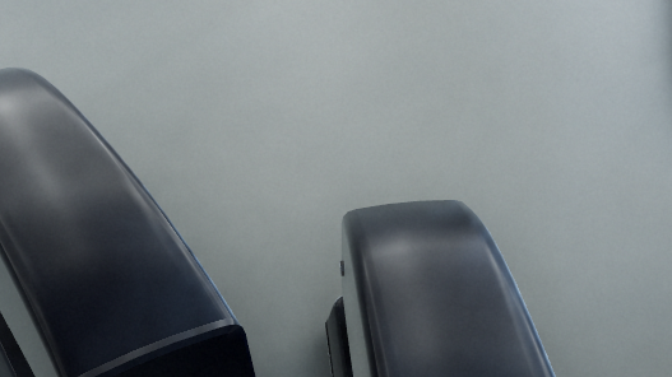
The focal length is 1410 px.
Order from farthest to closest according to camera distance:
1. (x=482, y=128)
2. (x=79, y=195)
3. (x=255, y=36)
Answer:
(x=255, y=36), (x=482, y=128), (x=79, y=195)

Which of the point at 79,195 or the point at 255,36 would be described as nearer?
the point at 79,195

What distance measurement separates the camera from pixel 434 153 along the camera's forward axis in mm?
321

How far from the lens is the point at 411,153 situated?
322mm

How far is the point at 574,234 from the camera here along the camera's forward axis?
0.299 meters

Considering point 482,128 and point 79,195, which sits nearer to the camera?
point 79,195

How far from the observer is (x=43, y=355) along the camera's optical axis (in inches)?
8.29

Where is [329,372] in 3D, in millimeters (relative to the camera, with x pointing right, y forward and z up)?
(-1, 272, -35)

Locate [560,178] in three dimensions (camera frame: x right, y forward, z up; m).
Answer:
(0.050, 0.313, 0.002)

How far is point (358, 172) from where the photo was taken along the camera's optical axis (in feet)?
1.040

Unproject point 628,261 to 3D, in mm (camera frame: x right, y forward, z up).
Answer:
(60, 292, -15)

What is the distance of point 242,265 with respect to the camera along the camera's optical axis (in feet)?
0.968

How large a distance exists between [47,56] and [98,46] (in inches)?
0.51

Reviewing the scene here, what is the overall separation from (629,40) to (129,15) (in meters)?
0.129

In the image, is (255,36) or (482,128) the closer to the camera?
(482,128)

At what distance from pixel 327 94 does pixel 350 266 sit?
0.108 metres

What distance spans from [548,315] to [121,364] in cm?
10.8

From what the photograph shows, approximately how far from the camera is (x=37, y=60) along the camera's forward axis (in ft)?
1.165

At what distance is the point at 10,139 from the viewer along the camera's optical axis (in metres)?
0.249

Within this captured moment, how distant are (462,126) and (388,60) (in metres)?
0.032

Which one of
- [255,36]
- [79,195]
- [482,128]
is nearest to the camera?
[79,195]

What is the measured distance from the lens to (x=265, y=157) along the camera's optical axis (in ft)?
1.058

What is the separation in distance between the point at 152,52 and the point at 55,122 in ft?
0.345
